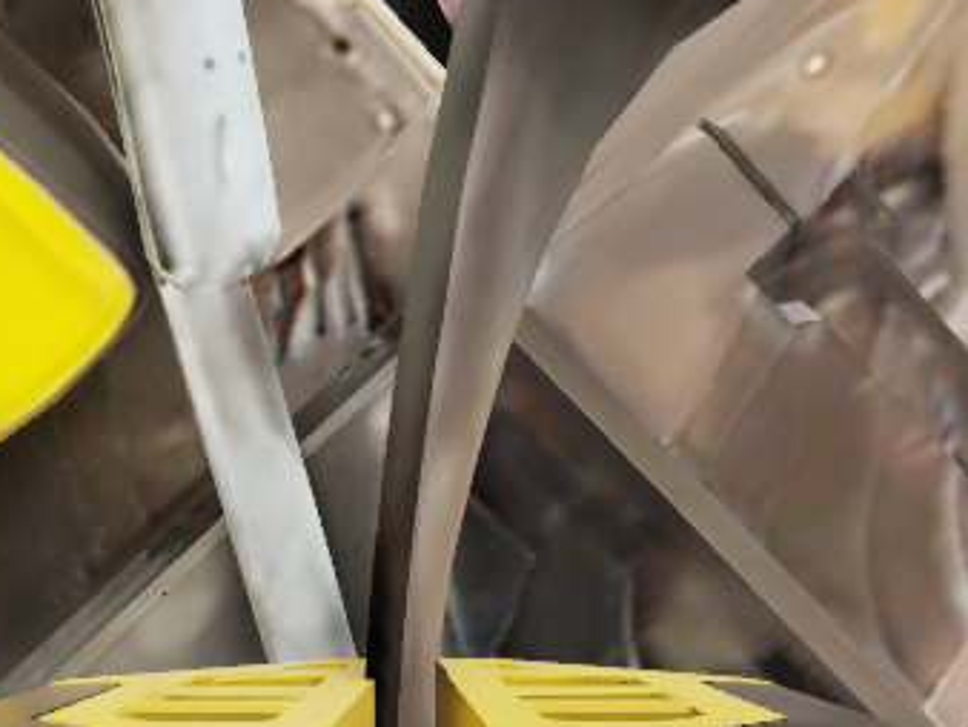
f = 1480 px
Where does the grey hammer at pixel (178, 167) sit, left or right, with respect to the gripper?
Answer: Left
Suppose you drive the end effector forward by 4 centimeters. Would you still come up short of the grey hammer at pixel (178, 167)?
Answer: Yes
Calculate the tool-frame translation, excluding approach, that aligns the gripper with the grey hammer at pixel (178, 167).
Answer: Left 3.7 centimeters, then up 4.4 centimeters
